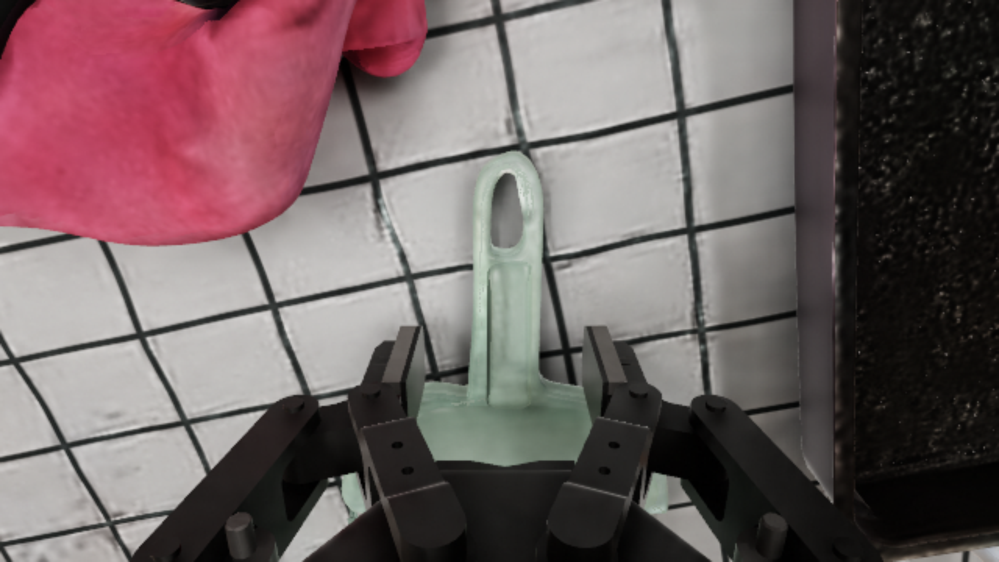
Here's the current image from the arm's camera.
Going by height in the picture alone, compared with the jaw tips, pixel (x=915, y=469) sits lower.
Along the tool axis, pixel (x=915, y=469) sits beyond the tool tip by 1 cm.
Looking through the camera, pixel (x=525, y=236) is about 20 cm away.
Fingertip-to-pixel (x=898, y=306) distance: 13 cm.
